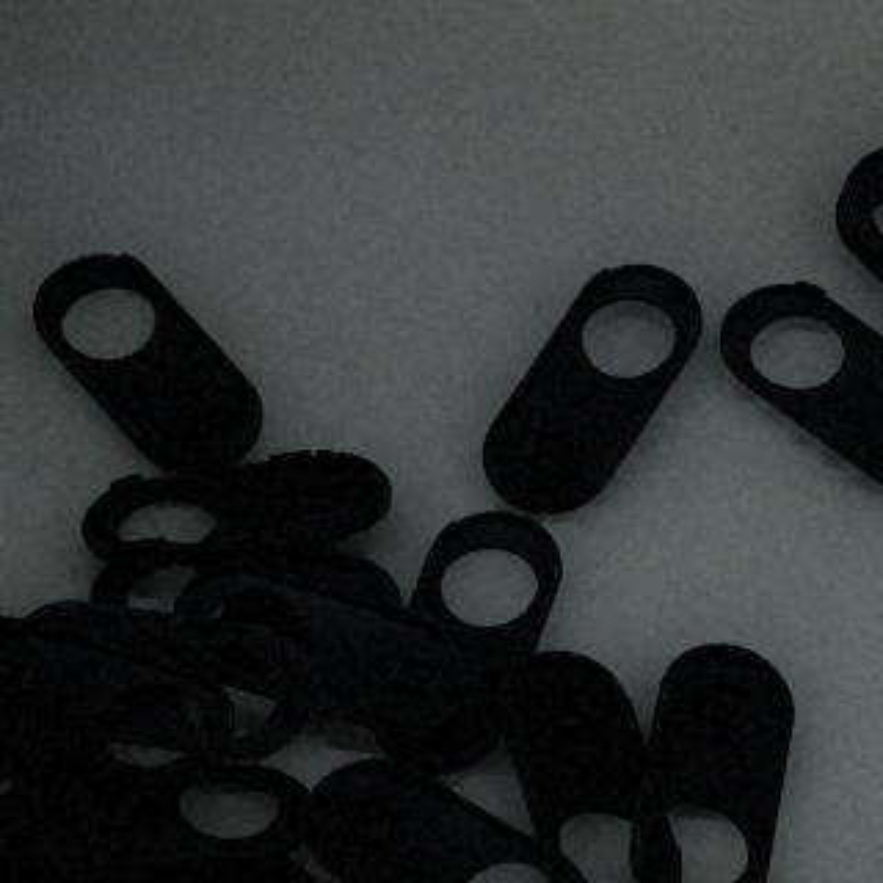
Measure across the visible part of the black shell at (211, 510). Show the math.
True span ~ 3.3 cm
Edge pixels: (80, 529), (391, 485)
Span in pixels = sqrt((391 - 80)**2 + (529 - 485)**2) = 314 px
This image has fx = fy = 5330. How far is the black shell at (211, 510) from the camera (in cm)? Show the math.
Depth = focal length * true span / span in pixels = 5330 * 3.3 / 314 = 56.0 cm
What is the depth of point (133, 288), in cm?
57.9
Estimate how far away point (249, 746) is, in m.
0.543
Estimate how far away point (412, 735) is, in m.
0.542
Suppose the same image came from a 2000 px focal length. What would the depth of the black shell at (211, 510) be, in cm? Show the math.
Depth = focal length * true span / span in pixels = 2000 * 3.3 / 314 = 21.0 cm
